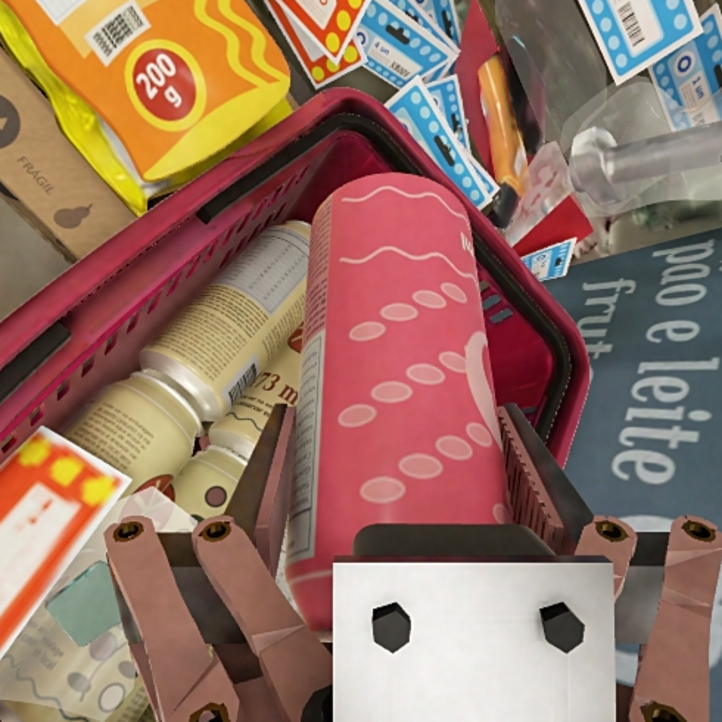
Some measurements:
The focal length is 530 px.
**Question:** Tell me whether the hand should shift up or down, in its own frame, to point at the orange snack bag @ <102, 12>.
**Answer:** Up

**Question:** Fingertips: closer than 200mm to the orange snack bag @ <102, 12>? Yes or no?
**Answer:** No

